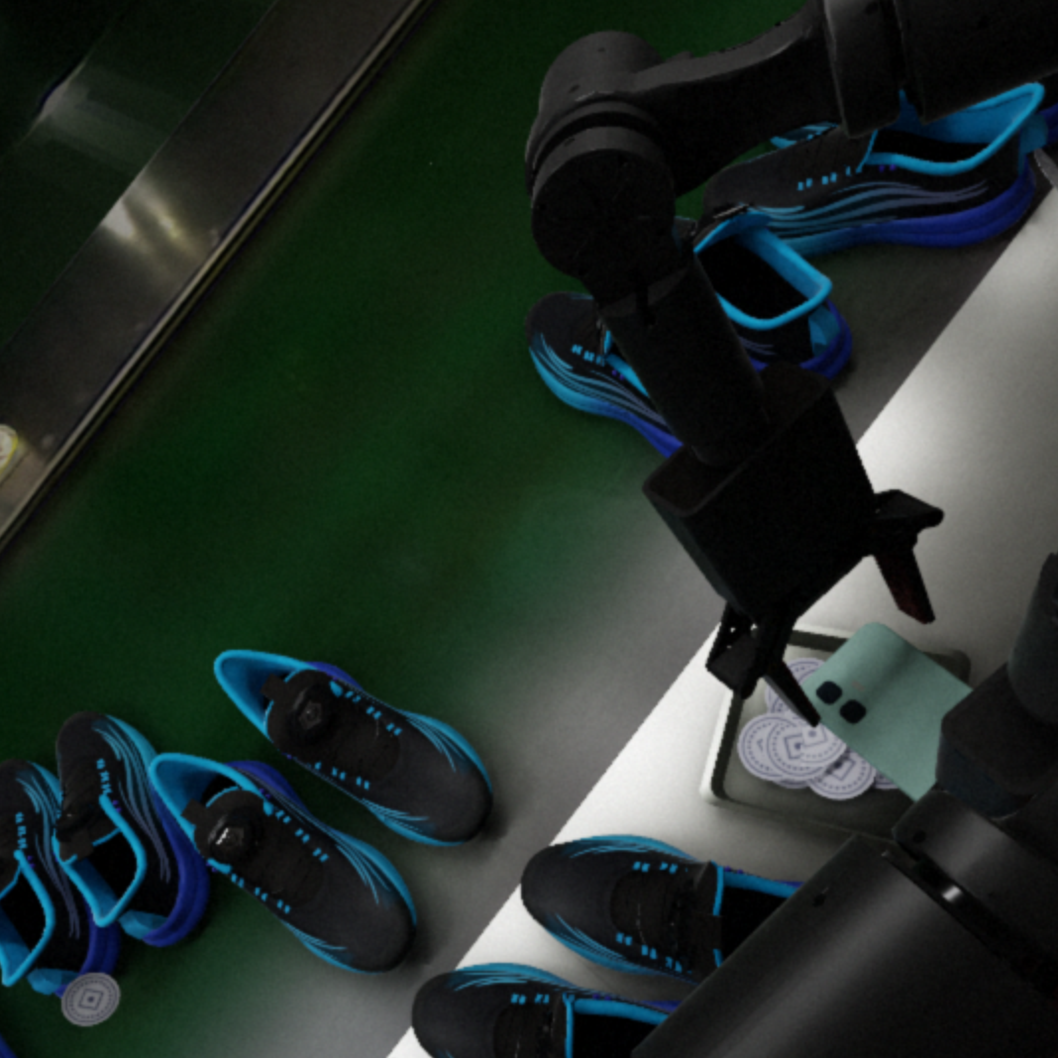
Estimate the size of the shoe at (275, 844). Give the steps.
Real size ≈ 27.4 cm
Edge pixels: (162, 753), (408, 952)
Apparent size = √((408 - 162)² + (952 - 753)²) = 316 px
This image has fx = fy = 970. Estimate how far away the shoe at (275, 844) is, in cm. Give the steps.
Depth = focal length · real size / apparent size = 970 · 27.4 / 316 = 84.1 cm
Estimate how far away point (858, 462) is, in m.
0.499
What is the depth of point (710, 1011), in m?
0.274
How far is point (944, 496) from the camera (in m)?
0.773
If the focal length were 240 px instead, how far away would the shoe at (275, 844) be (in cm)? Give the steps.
Depth = focal length · real size / apparent size = 240 · 27.4 / 316 = 20.8 cm
